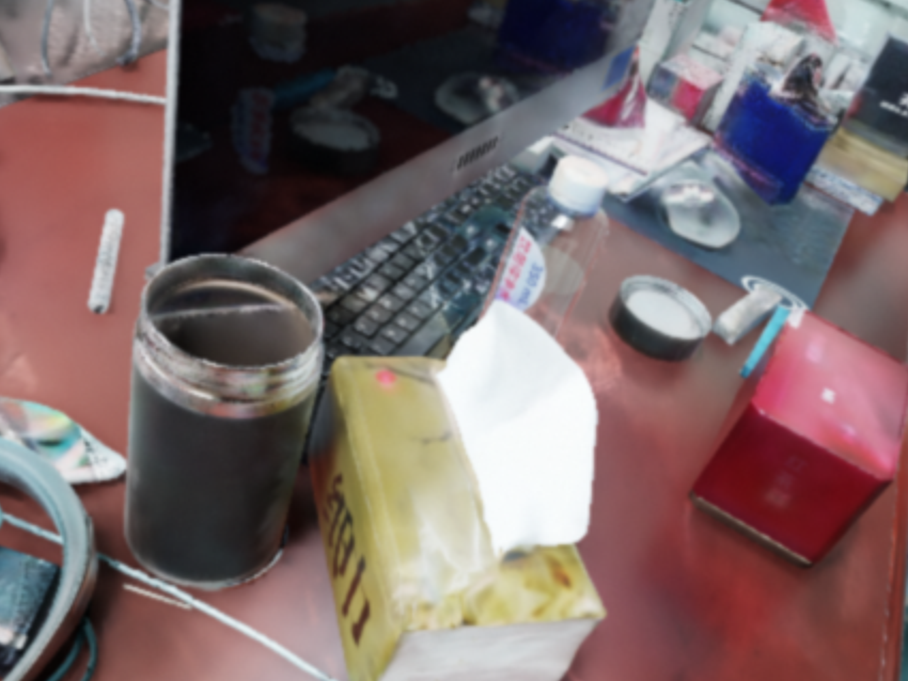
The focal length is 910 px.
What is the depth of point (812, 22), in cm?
108.6
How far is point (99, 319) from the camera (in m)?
0.57
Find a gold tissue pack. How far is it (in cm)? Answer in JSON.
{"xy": [383, 566], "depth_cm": 40.0}
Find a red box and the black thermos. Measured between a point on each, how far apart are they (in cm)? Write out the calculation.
Red box: at (847, 430), depth: about 57.0 cm
Black thermos: at (223, 462), depth: about 39.5 cm
Difference in the image plane: about 34.1 cm
Depth difference = 57.0 - 39.5 = 17.5 cm
Distance = sqrt(difference in the image plane^2 + depth difference^2) = sqrt(34.1^2 + 17.5^2) = 38.3 cm
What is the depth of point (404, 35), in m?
0.48
